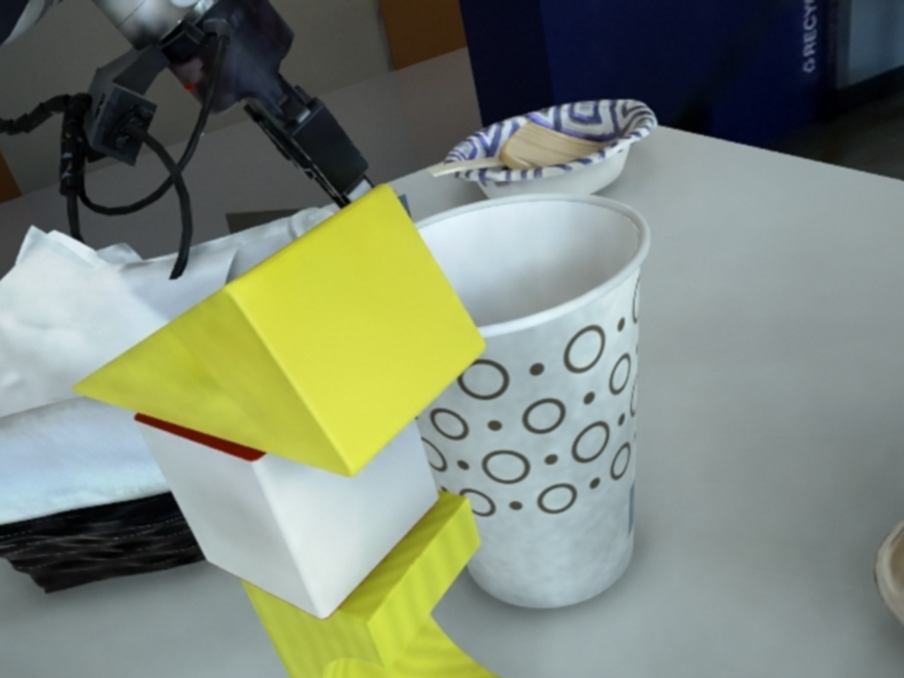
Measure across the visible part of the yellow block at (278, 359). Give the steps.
Actual span ≈ 2.6 cm
Edge pixels: (228, 283), (354, 475)
Span in the image = sqrt((354 - 228)^2 + (475 - 283)^2) = 230 px
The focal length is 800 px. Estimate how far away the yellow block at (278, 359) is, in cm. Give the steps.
Distance from the camera = focal length * actual span / span in the image = 800 * 2.6 / 230 = 9.0 cm
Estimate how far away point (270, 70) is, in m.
0.485
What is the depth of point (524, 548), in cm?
24.5
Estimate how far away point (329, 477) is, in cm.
11.2
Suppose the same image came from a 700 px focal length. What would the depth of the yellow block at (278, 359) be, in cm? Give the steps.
Distance from the camera = focal length * actual span / span in the image = 700 * 2.6 / 230 = 7.9 cm
